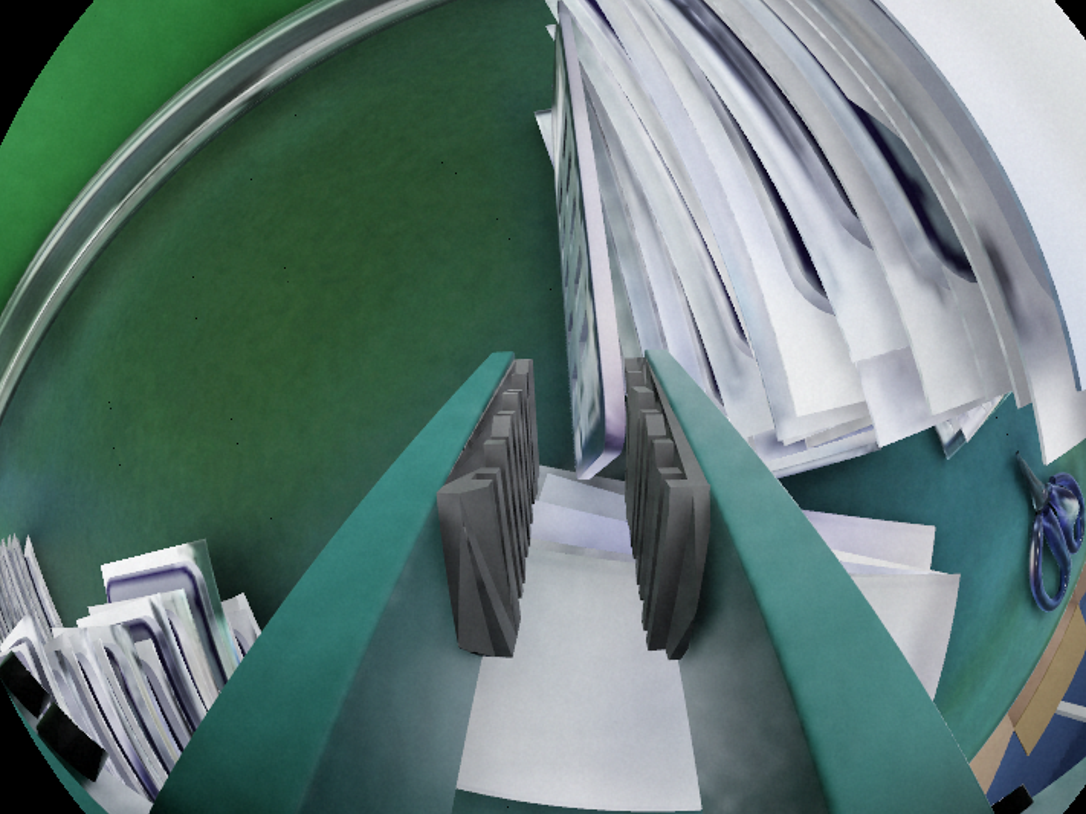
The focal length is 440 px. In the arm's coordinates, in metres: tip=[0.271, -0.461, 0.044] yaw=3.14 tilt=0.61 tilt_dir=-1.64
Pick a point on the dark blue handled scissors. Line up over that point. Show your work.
Dark blue handled scissors: pixel (1059, 503)
Going straight down, the gripper lands at: (573, 457)
Error right in the picture ≈ 0.286 m
Error up in the picture ≈ -0.043 m
Picture right, in the arm's axes = (cos(yaw), sin(yaw)) = (cos(3.14), sin(3.14)) = (-1.000, 0.002)
Picture up, in the arm's axes = (-sin(yaw), cos(yaw)) = (-0.002, -1.000)
Move = error right × picture right + error up × picture up = 0.286 × (-1.000, 0.002) + (-0.043) × (-0.002, -1.000) = (-0.286, 0.044) m
New position = tip + move = (0.271, -0.461) + (-0.286, 0.044) = (-0.015, -0.417) m
Distance to move = √((-0.286)² + 0.044²) = 0.289 m
Lined up already (within 0.02 m)? 0.289 ≥ 0.02, so no
